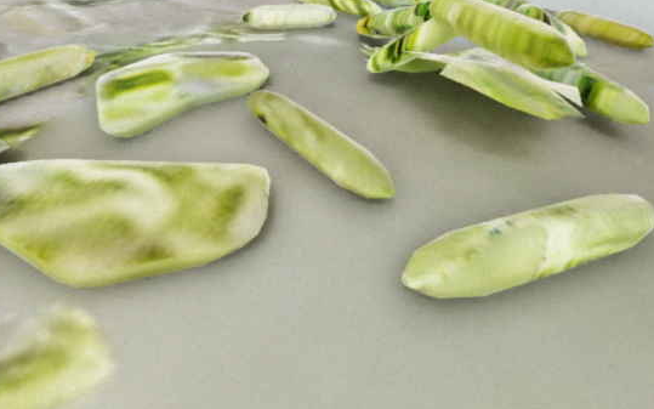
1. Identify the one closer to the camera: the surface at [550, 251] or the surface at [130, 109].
The surface at [550, 251]
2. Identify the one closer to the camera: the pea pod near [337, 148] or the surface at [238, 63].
The pea pod near [337, 148]
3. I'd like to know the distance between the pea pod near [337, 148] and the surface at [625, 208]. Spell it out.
Sixty-four millimetres
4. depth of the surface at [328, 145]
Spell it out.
Ninety-five millimetres
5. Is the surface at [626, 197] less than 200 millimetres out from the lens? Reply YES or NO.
YES
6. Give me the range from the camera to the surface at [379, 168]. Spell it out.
Ninety-one millimetres
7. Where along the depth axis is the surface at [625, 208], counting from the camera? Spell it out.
Eighty-six millimetres
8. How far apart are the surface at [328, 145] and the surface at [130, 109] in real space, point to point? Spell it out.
Sixty-three millimetres
